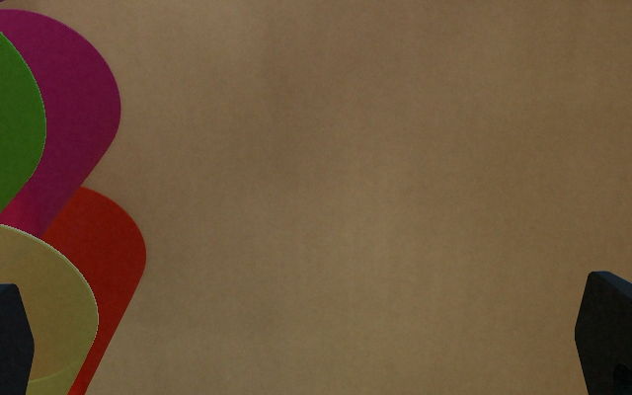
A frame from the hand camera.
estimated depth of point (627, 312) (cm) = 10.1
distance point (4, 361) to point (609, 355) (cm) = 8.9
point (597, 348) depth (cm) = 11.2
